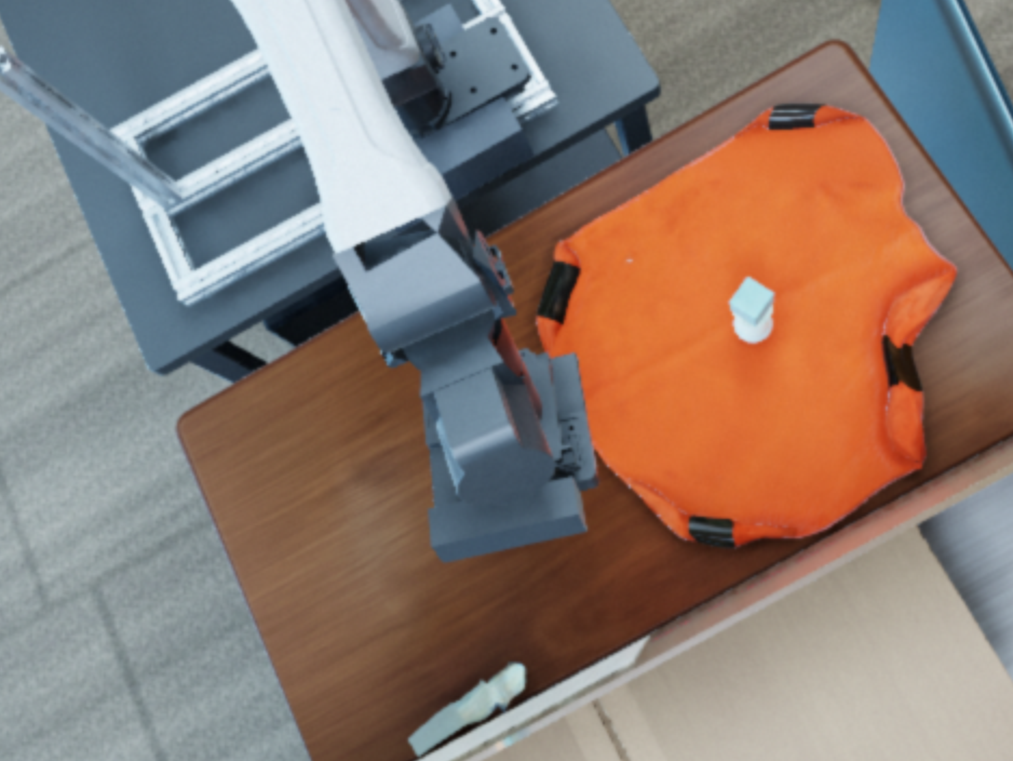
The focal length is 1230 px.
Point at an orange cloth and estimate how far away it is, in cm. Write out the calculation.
Location: (713, 403)
Opposite edges: (665, 177), (869, 497)
Size in pixels = sqrt((869 - 665)^2 + (497 - 177)^2) = 379 px
Real size: about 29.5 cm
Depth = focal length * real size / size in pixels = 1230 * 29.5 / 379 = 95.7 cm
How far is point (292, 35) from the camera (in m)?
0.629
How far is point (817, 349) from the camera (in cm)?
93.8
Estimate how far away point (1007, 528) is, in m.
0.987
